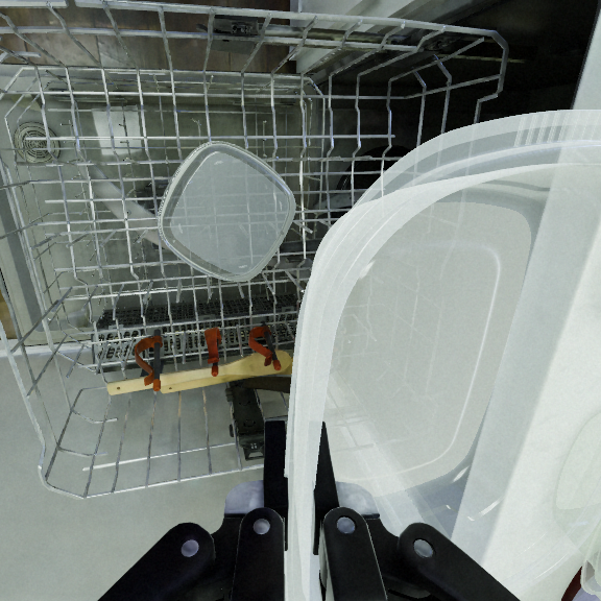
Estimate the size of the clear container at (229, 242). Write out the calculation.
Physical span ≈ 15.6 cm
Edges: (190, 265), (261, 158)
Span in the image = sqrt((261 - 190)^2 + (265 - 158)^2) = 128 px
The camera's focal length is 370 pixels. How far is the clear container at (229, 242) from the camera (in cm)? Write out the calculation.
Distance = focal length * physical span / span in the image = 370 * 15.6 / 128 = 45.1 cm
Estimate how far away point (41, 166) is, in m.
0.463
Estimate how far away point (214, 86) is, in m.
0.761
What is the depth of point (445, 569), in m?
0.088
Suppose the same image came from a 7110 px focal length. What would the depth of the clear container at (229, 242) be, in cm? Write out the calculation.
Distance = focal length * physical span / span in the image = 7110 * 15.6 / 128 = 866.5 cm
